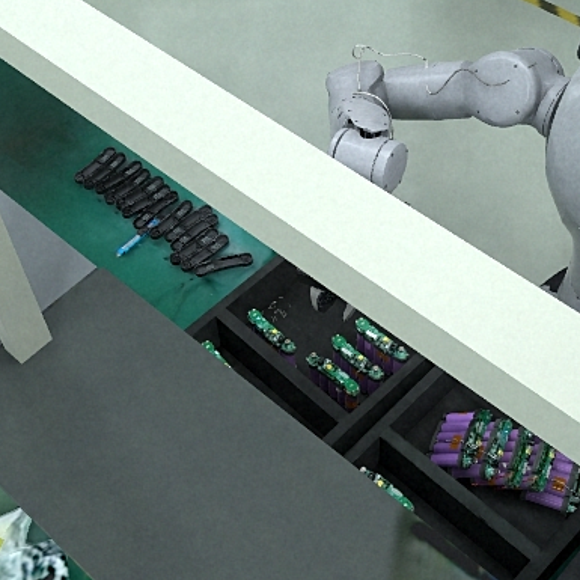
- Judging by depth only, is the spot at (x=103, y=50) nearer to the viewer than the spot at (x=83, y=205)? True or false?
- true
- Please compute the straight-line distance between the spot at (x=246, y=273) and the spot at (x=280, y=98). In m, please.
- 1.45 metres
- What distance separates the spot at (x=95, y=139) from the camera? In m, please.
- 2.39 metres
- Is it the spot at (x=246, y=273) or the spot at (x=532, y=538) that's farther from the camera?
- the spot at (x=246, y=273)
